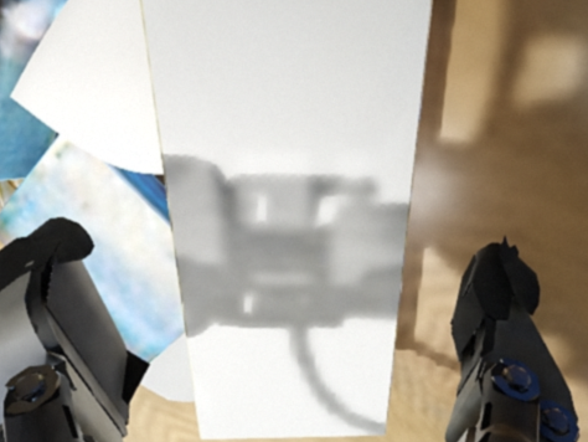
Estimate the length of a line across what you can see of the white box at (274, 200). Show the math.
Physical size ≈ 7.5 cm
Opposite edges: (167, 200), (410, 200)
Size in the image = 410 - 167 = 243 px
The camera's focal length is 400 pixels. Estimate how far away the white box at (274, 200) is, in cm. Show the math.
Depth = focal length * physical size / size in the image = 400 * 7.5 / 243 = 12.3 cm
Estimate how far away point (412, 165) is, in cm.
11.8
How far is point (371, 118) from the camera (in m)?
0.113
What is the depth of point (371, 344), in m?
0.143
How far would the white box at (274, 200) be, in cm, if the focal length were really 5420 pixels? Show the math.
Depth = focal length * physical size / size in the image = 5420 * 7.5 / 243 = 167.3 cm
